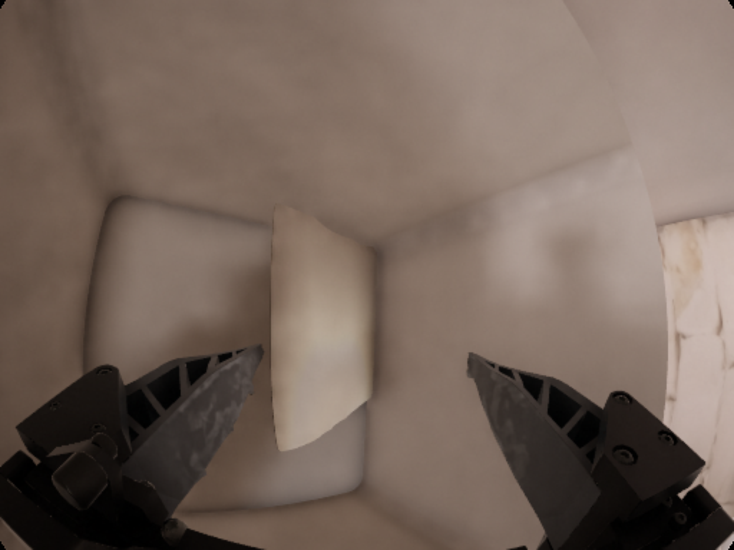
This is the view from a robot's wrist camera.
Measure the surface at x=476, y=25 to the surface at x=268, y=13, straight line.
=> 6.4 cm
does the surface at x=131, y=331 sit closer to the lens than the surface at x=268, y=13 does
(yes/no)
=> No
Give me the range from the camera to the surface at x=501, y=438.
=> I'd say 8.0 cm.
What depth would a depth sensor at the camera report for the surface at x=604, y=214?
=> I'd estimate 13.1 cm.
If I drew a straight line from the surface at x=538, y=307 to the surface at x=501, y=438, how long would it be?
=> Estimated: 9.8 cm.
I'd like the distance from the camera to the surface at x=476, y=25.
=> It's 7.1 cm away.
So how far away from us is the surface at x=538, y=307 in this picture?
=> Looks like 15.5 cm.
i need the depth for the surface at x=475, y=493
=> Its depth is about 15.5 cm.
